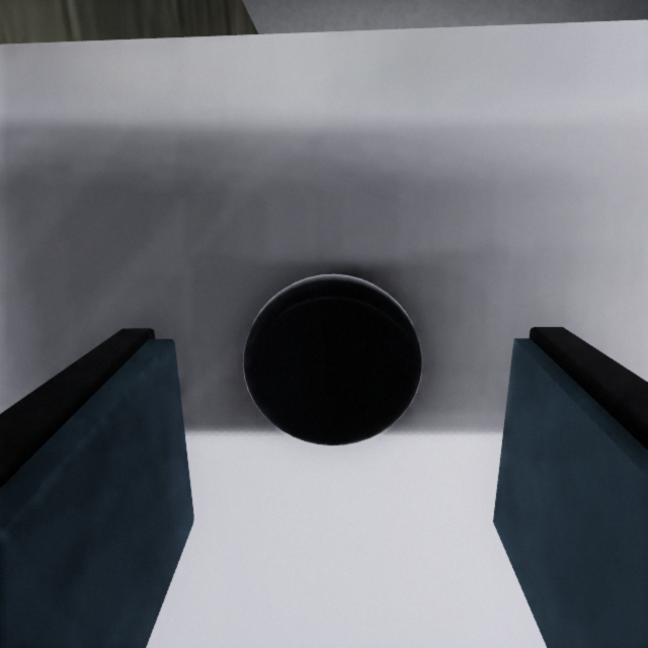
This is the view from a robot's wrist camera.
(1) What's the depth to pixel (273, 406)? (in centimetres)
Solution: about 9.1 cm
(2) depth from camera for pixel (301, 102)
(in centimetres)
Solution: about 8.3 cm
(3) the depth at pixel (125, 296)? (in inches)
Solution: about 3.7 in
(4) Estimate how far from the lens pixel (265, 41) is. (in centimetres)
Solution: about 8.1 cm
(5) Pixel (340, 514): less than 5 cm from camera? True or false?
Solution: false
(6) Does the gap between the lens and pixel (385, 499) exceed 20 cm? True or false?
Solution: false
